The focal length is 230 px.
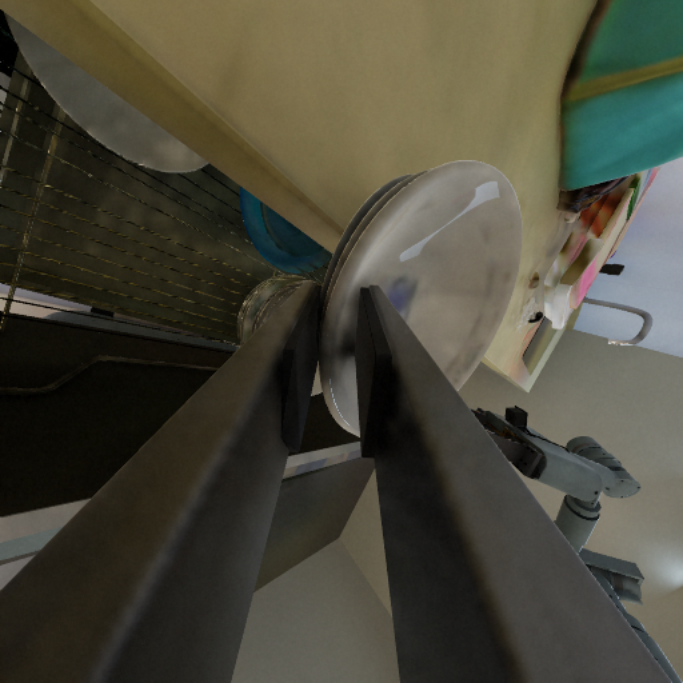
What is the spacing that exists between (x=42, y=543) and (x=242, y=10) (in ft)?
3.318

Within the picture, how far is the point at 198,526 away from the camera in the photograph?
18 mm

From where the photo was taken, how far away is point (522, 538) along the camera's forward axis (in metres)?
0.017

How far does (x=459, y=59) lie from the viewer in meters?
0.157

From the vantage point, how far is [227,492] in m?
0.023

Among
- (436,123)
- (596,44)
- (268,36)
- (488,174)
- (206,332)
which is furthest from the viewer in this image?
(206,332)

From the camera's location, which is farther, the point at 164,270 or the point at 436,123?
the point at 164,270

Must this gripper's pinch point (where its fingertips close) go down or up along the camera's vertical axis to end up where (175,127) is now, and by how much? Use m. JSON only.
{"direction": "up", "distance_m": 0.092}

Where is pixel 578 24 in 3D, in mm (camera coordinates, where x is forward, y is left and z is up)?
(237, -244, 326)

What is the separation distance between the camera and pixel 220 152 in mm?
112

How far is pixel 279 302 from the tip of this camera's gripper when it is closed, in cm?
29.6

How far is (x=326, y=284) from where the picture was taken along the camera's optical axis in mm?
73

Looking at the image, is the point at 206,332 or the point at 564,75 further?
the point at 206,332

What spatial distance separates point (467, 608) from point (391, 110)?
201 mm

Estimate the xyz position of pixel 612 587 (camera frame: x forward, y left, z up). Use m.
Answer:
(0.505, -0.597, -0.541)

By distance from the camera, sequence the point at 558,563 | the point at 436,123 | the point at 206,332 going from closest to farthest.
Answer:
1. the point at 558,563
2. the point at 436,123
3. the point at 206,332

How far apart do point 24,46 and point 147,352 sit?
333 mm

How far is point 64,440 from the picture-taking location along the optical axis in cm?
19.3

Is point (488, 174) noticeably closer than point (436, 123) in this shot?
Yes

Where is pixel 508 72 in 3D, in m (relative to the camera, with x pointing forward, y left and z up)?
(0.195, -0.142, 0.228)

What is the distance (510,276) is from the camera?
10.5 cm

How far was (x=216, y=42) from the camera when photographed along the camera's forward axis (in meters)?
0.083

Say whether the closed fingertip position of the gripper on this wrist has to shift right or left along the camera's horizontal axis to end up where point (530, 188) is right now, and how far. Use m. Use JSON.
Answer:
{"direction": "right", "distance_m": 0.262}

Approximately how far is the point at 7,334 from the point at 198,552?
476 mm

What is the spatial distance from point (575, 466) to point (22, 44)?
75.5 cm

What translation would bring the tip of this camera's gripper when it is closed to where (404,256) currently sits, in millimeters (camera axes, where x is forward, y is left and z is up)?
(2, -27, 27)

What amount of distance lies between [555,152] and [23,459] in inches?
26.17
